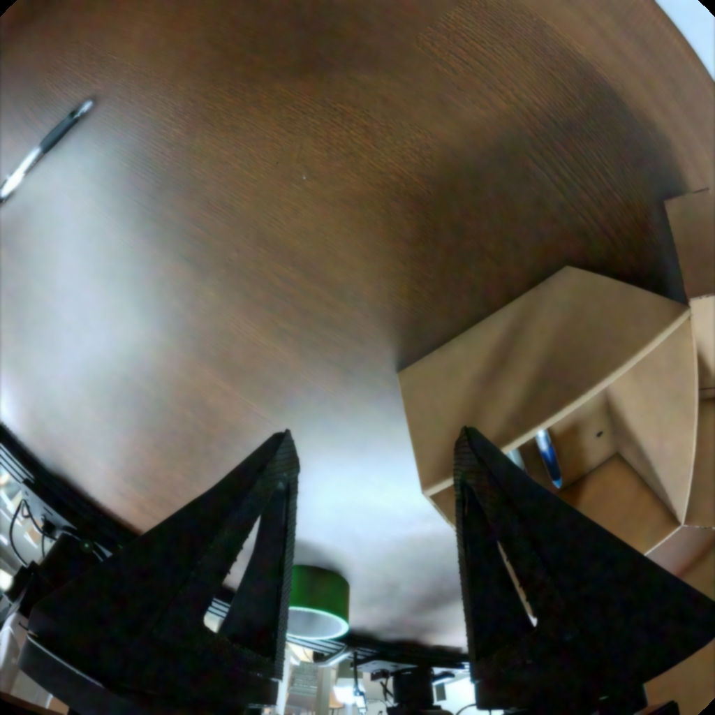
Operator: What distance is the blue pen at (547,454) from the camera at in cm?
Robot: The camera is 21.9 cm from the blue pen at (547,454).
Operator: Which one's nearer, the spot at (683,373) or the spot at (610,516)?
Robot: The spot at (683,373) is the nearer one.
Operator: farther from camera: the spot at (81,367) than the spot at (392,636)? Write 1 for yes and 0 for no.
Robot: 0
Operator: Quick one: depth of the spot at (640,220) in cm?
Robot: That's 16.5 cm.
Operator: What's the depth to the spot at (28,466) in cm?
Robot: Depth: 24.7 cm.
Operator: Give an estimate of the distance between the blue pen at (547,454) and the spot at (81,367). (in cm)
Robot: It comes to 36.9 cm.
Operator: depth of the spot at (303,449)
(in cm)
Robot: 23.3 cm, roughly.
